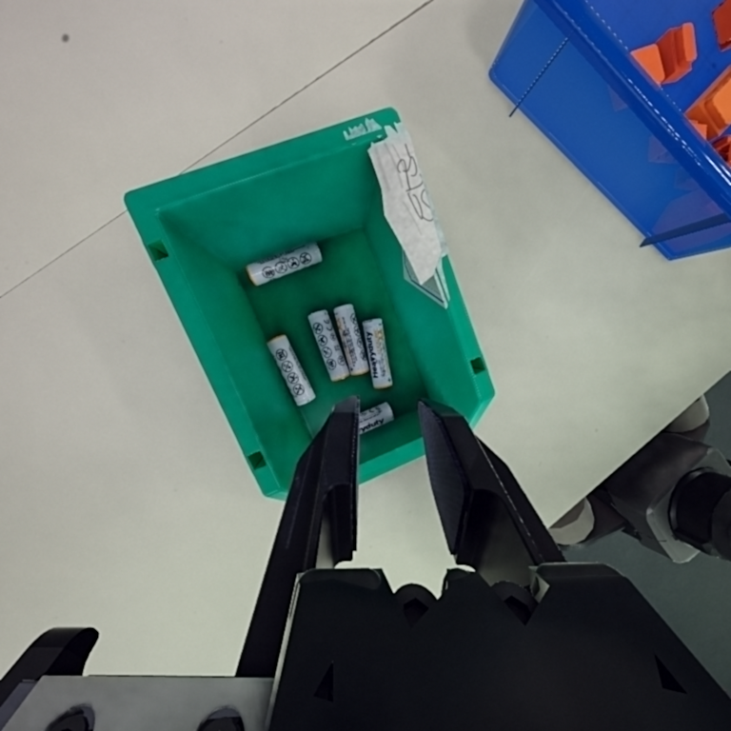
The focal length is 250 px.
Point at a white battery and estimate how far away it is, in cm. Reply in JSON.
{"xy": [317, 320], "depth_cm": 17.3}
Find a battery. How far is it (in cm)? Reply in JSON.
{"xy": [370, 416], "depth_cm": 18.2}
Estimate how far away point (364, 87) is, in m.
0.184
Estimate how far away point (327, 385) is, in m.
0.190
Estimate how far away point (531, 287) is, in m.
0.210
